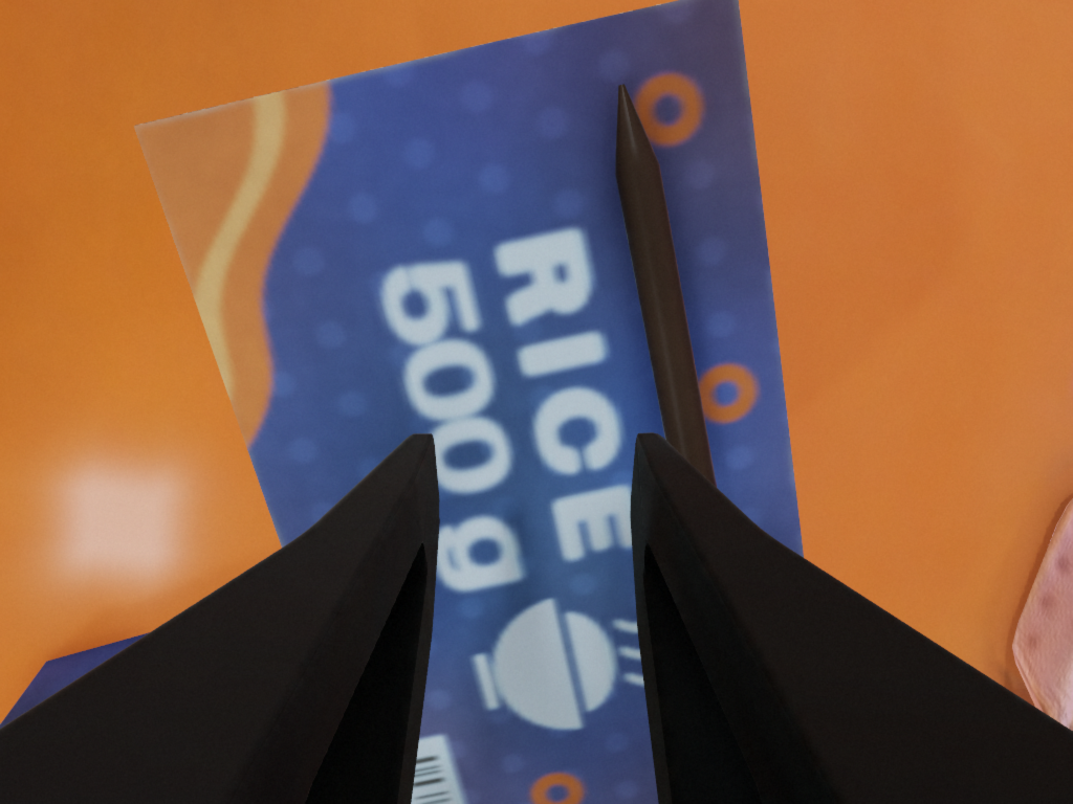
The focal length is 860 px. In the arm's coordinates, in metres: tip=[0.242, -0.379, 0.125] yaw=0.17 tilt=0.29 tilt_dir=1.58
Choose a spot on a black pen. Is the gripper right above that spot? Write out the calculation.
Black pen: at (686, 426)
Where the gripper would land: (522, 358)
Offset right in the picture ≈ 0.030 m
Offset up in the picture ≈ -0.012 m
Picture right, in the arm's axes = (cos(yaw), sin(yaw)) = (cos(0.17), sin(0.17)) = (0.986, 0.169)
Picture up, in the arm's axes = (-sin(yaw), cos(yaw)) = (-0.169, 0.986)
Move = offset right × picture right + offset up × picture up = 0.030 × (0.986, 0.169) + (-0.012) × (-0.169, 0.986) = (0.032, -0.007) m
Goal = tip + move = (0.242, -0.379) + (0.032, -0.007) = (0.274, -0.386) m
Distance to move = √(0.032² + (-0.007)²) = 0.033 m
Lined up (within 0.02 m)? 0.033 ≥ 0.02, so no
